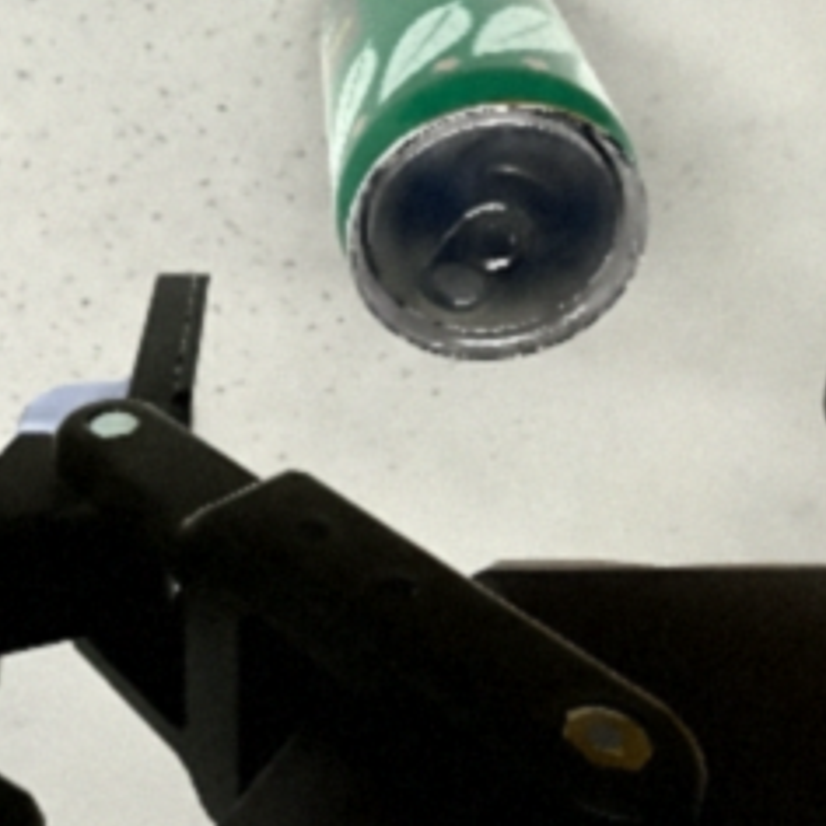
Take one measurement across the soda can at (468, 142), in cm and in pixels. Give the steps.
Physical span ≈ 5.2 cm
Endpoints: (332, 173), (615, 110)
Span in the image = √((615 − 332)² + (173 − 110)²) = 290 px
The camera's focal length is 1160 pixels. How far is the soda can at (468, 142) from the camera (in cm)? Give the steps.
Depth = focal length × physical span ÷ span in the image = 1160 × 5.2 ÷ 290 = 20.8 cm
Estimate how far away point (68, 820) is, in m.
0.485
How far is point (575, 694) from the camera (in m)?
0.076
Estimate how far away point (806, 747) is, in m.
0.080
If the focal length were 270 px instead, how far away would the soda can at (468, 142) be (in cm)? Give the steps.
Depth = focal length × physical span ÷ span in the image = 270 × 5.2 ÷ 290 = 4.8 cm
